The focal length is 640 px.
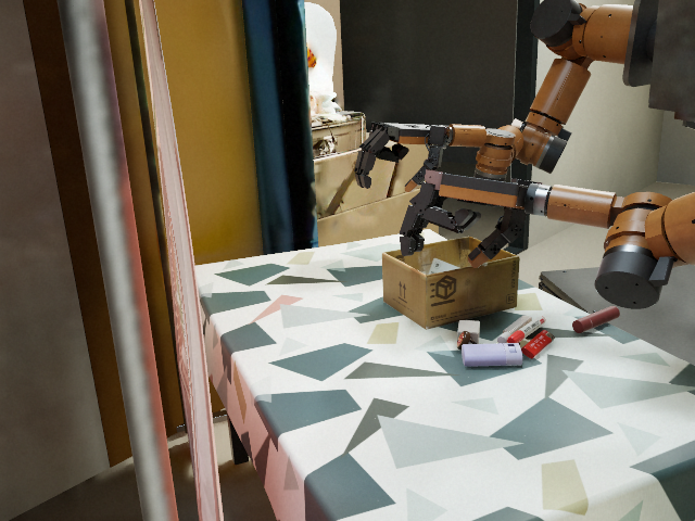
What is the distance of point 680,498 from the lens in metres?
0.730

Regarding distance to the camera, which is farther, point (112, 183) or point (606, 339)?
point (606, 339)

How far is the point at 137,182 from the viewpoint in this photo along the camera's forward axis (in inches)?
58.51

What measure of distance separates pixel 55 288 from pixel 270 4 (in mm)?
896

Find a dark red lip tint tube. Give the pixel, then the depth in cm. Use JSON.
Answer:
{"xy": [597, 317], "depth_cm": 108.0}

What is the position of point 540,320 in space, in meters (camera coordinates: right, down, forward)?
(0.326, 0.102, 1.085)

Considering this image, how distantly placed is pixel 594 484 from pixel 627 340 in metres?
0.400

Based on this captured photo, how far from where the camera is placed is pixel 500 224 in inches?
42.07

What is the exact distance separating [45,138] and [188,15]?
1.477 ft

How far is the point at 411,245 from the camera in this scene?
3.441ft

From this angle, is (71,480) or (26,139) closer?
(26,139)

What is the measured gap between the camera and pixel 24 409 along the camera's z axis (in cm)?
138.7

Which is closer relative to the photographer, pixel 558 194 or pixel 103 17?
pixel 103 17

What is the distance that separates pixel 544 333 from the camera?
3.406 feet

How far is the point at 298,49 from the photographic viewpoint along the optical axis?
5.826 ft

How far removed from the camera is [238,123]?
1.670m

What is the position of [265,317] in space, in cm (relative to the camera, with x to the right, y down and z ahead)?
(-15.3, 10.7, 119.7)

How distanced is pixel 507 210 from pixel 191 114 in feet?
2.843
